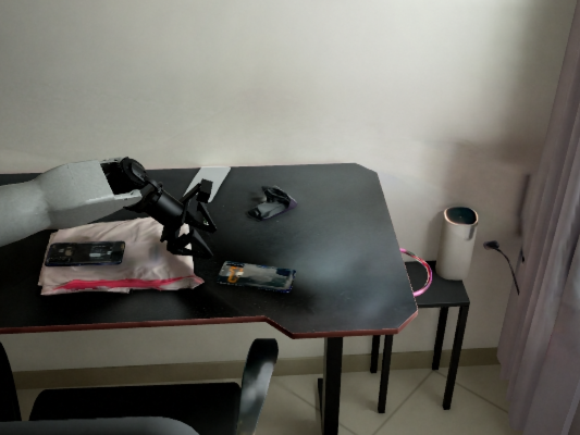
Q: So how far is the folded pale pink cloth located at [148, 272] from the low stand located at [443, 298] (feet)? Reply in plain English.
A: The distance separating the folded pale pink cloth located at [148, 272] and the low stand located at [443, 298] is roughly 2.8 ft.
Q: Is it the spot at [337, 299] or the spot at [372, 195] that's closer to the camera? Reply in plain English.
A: Measured from the camera, the closer of the spot at [337, 299] and the spot at [372, 195] is the spot at [337, 299].
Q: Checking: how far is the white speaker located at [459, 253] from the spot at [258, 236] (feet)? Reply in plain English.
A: The white speaker located at [459, 253] and the spot at [258, 236] are 2.1 ft apart.
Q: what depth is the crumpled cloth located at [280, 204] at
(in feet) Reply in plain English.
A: The image puts the crumpled cloth located at [280, 204] at a depth of 5.8 ft.
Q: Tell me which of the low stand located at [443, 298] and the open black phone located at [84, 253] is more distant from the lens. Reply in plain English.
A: Between the low stand located at [443, 298] and the open black phone located at [84, 253], the more distant from the lens is the low stand.
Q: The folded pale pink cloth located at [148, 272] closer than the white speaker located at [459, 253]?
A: Yes
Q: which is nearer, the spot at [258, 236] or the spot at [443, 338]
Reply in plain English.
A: The spot at [258, 236] and the spot at [443, 338] differ in depth, and the closer of them is the spot at [258, 236].
